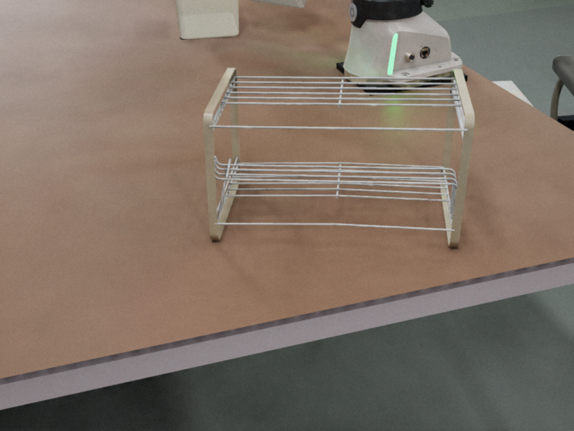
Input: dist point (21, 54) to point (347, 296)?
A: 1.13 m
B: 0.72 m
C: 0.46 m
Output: A: 1.13 m
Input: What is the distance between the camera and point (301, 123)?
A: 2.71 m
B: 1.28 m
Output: B: 1.28 m
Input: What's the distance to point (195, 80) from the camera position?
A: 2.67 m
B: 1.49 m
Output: B: 1.49 m
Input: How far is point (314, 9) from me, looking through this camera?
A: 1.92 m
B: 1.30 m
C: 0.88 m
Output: A: 1.92 m
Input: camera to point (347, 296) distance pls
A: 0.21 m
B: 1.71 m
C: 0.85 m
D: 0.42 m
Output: C: 0.85 m
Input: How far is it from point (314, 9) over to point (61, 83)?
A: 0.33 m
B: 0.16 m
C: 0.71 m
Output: C: 0.71 m
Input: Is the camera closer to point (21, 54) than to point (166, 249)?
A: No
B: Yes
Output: A: No
